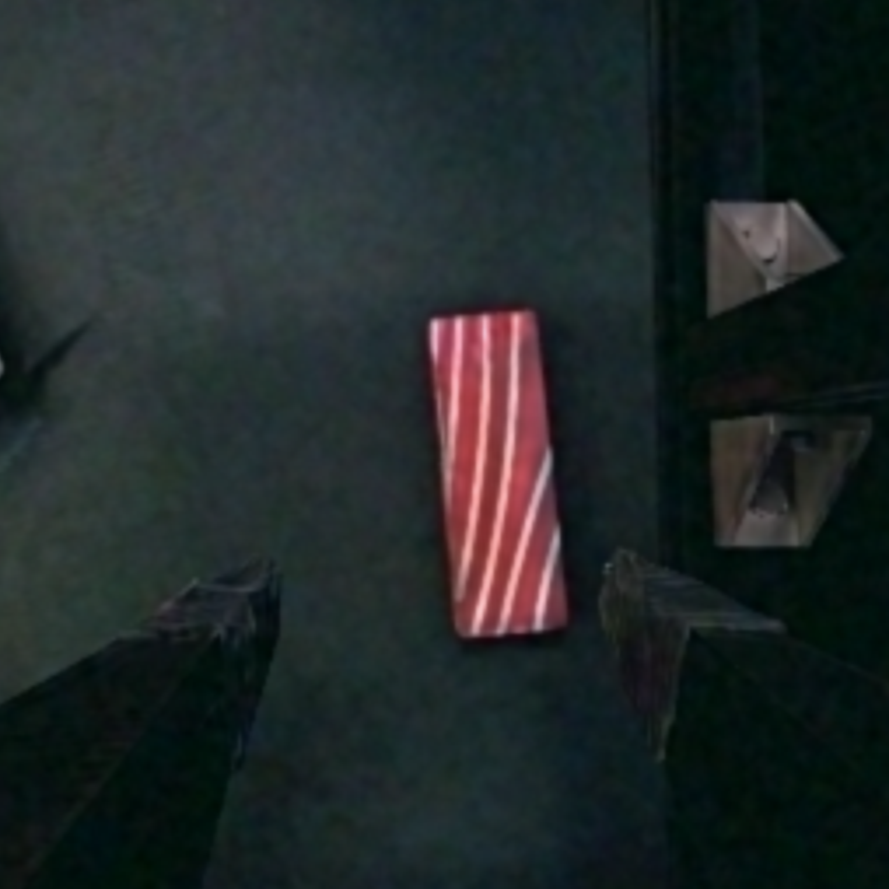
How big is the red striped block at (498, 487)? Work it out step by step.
True span ≈ 7.5 cm
Edge pixels: (482, 315), (512, 633)
Span in pixels = √((512 - 482)² + (633 - 315)²) = 319 px
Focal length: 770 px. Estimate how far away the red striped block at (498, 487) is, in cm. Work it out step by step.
Depth = focal length × true span / span in pixels = 770 × 7.5 / 319 = 18.1 cm
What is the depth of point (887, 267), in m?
0.107
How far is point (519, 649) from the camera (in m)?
0.189
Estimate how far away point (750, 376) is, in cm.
14.6
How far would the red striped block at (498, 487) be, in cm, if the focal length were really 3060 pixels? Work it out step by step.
Depth = focal length × true span / span in pixels = 3060 × 7.5 / 319 = 71.9 cm
